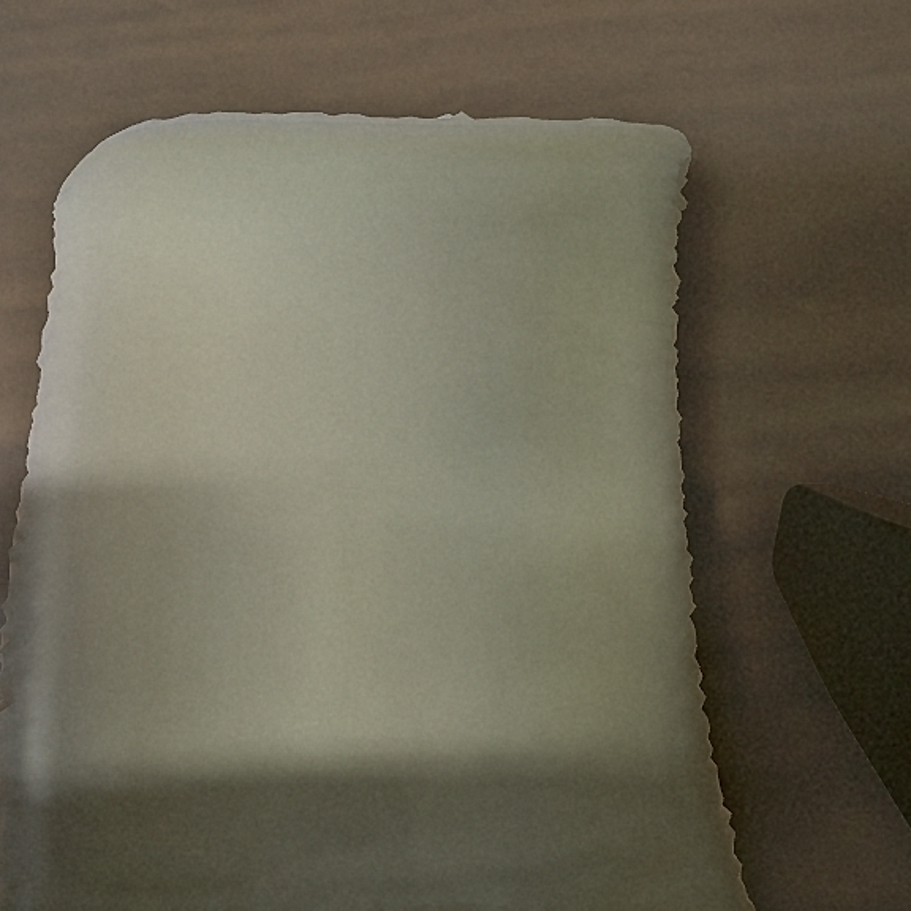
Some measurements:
Estimate how far point (x=715, y=15) sits to the left or right of the gripper tips.
[A] 49 millimetres left
[B] 49 millimetres right
B
Give the sideways, vertical and forward/back distances from the fingertips to point (x=638, y=393).
[A] 30 millimetres left / 13 millimetres up / 8 millimetres forward
[B] 30 millimetres right / 13 millimetres up / 8 millimetres forward
B
how much up/down does the arm need to go, in the gripper's frame, to face point (x=715, y=15) straight on
[A] 55 millimetres up
[B] 55 millimetres down
A
how much further does the gripper need to advance to be level with point (x=715, y=15)
[A] 53 millimetres
[B] 114 millimetres
A
